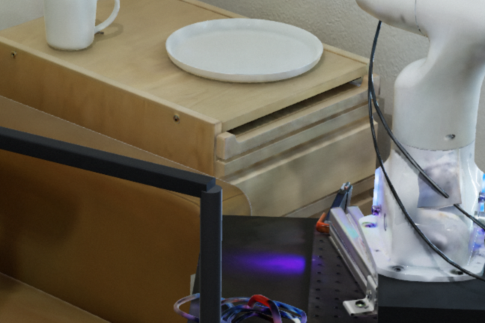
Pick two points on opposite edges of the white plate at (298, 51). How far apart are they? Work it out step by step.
Actual size ≈ 26.4 cm
Edges: (166, 50), (323, 50)
Size in pixels = 323 − 166 = 157 px
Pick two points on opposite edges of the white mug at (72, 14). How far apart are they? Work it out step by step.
Actual size ≈ 12.6 cm
Edges: (44, 17), (118, 11)
Size in pixels = √((118 − 44)² + (17 − 11)²) = 74 px
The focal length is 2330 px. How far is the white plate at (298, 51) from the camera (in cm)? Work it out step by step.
Distance = focal length × actual size ÷ size in pixels = 2330 × 26.4 ÷ 157 = 391.8 cm
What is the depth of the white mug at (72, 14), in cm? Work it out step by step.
Distance = focal length × actual size ÷ size in pixels = 2330 × 12.6 ÷ 74 = 396.7 cm
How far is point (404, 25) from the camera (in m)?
2.995
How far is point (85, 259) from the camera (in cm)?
366.5
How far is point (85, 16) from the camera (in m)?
3.903
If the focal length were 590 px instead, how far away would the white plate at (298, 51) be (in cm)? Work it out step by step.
Distance = focal length × actual size ÷ size in pixels = 590 × 26.4 ÷ 157 = 99.2 cm
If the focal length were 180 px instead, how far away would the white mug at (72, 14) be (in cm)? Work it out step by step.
Distance = focal length × actual size ÷ size in pixels = 180 × 12.6 ÷ 74 = 30.6 cm
